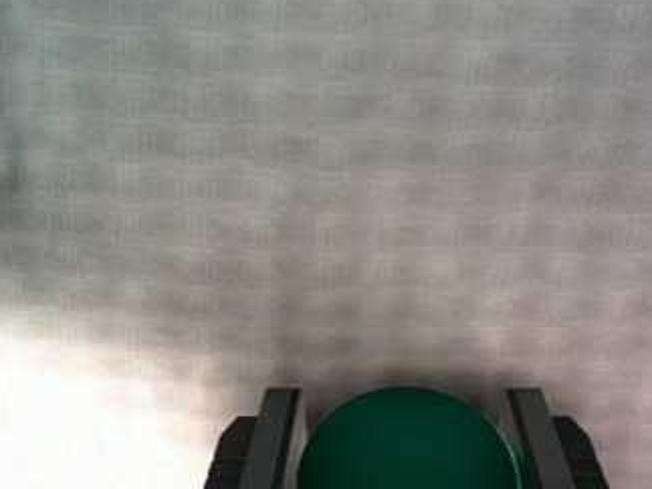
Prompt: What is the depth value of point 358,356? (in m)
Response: 0.134 meters

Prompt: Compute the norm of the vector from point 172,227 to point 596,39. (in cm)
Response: 7.8 centimeters

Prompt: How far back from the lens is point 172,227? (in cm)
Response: 12.5 centimeters

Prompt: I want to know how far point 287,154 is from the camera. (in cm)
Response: 11.8 centimeters

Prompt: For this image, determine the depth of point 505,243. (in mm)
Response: 122 millimeters

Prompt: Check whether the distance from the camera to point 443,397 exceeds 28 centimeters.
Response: no

